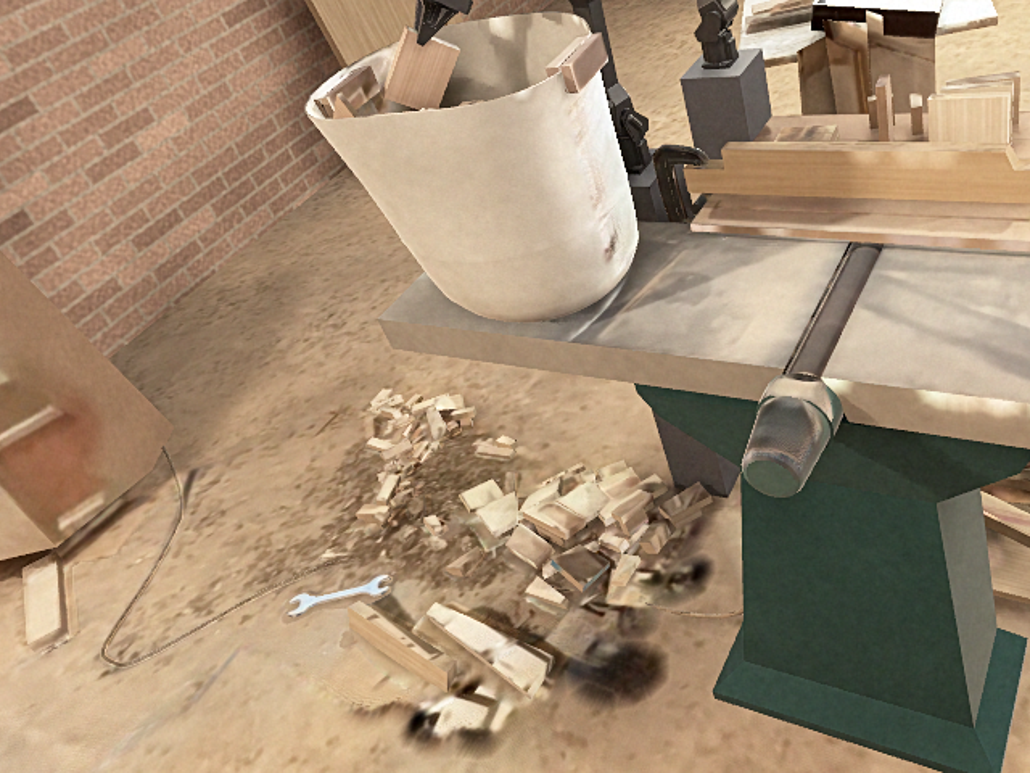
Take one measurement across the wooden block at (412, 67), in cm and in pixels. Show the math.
Real size ~ 8.8 cm
Opposite edges: (392, 60), (448, 81)
Apparent size = sqrt((448 - 392)**2 + (81 - 60)**2) = 60 px
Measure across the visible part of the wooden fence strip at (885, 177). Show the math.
Real size ~ 8.8 cm
Opposite edges: (885, 199), (887, 141)
Apparent size = sqrt((887 - 885)**2 + (199 - 141)**2) = 58 px
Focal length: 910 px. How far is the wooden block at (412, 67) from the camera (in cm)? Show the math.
Distance = focal length * real size / apparent size = 910 * 8.8 / 60 = 133.5 cm
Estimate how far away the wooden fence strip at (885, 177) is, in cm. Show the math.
Distance = focal length * real size / apparent size = 910 * 8.8 / 58 = 138.1 cm
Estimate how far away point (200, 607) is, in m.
2.323
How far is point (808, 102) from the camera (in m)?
2.133
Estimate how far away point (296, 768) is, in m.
1.883
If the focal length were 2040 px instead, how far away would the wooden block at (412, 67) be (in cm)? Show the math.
Distance = focal length * real size / apparent size = 2040 * 8.8 / 60 = 299.2 cm
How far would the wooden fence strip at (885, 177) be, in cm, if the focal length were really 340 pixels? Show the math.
Distance = focal length * real size / apparent size = 340 * 8.8 / 58 = 51.6 cm
